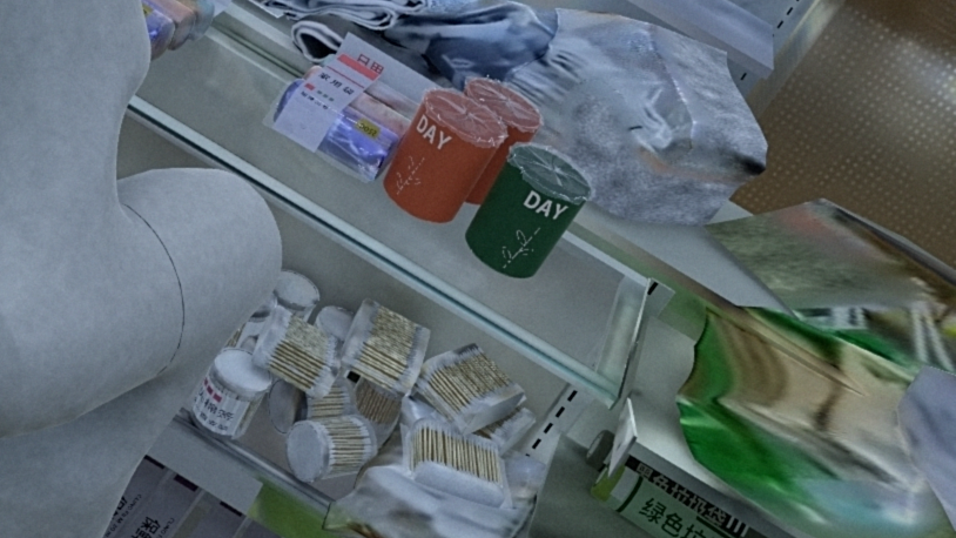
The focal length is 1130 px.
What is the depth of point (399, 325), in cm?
116.1
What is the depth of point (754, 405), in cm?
100.2
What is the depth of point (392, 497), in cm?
103.1
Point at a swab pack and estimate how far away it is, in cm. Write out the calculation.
Position in the image: (429, 448)
Edge pixels: (401, 442), (507, 480)
Apparent span = √((507 - 401)² + (480 - 442)²) = 113 px
Real span ≈ 11.7 cm
Distance = focal length × real span / apparent span = 1130 × 11.7 / 113 = 117.0 cm
